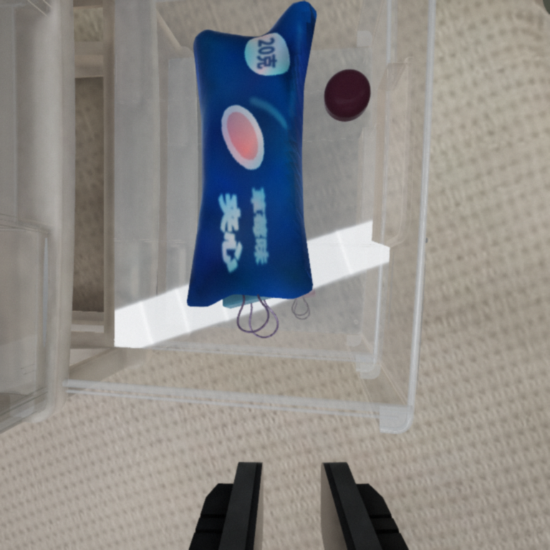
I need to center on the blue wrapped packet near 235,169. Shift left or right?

left

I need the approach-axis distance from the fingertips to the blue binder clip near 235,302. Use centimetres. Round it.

about 7 centimetres

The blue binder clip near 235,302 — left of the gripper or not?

yes

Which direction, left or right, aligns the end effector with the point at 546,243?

right

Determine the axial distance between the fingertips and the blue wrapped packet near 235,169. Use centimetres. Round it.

about 6 centimetres

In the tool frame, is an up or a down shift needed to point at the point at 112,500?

down

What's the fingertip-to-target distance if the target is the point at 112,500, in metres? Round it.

about 0.25 metres

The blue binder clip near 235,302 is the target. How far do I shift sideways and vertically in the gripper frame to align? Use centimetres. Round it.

left 2 centimetres / up 5 centimetres

